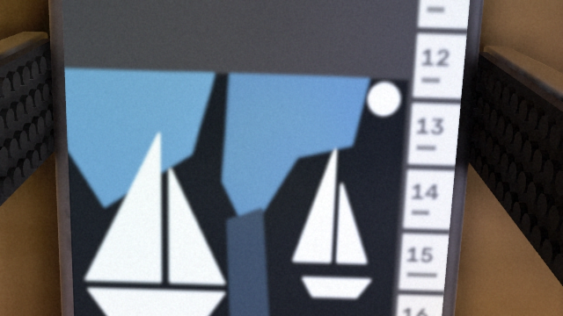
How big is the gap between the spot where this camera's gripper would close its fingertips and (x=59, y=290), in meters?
0.061

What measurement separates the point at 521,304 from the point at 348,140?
5.5 centimetres

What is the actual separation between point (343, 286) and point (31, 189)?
6.5cm

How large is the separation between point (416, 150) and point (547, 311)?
5.0cm

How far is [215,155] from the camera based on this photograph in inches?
4.54

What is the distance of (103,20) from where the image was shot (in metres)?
0.111

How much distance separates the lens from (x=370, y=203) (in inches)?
4.61

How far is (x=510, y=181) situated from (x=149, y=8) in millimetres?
66

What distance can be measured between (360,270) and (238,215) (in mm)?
25

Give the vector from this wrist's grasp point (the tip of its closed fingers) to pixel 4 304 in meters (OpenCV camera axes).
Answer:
(-0.055, 0.046, 0.003)

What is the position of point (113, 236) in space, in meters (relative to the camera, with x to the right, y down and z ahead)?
(-0.031, 0.014, 0.118)

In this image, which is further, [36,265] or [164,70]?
[36,265]

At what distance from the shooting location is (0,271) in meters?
0.134

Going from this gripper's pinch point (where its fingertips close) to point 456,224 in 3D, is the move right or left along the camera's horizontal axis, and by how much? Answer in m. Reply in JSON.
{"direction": "right", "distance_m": 0.035}

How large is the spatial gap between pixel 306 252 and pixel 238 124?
0.027 meters

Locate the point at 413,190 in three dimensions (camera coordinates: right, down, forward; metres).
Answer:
(0.024, 0.006, 0.117)

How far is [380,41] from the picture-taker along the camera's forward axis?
0.365 ft

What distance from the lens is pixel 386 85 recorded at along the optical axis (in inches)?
4.44

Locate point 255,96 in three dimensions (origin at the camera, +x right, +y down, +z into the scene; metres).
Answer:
(-0.005, -0.011, 0.113)

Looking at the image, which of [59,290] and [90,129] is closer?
[90,129]

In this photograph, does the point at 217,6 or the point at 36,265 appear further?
the point at 36,265

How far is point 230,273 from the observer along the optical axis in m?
0.120

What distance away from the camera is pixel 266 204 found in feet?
0.385

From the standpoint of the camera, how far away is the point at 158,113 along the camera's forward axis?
4.48 inches
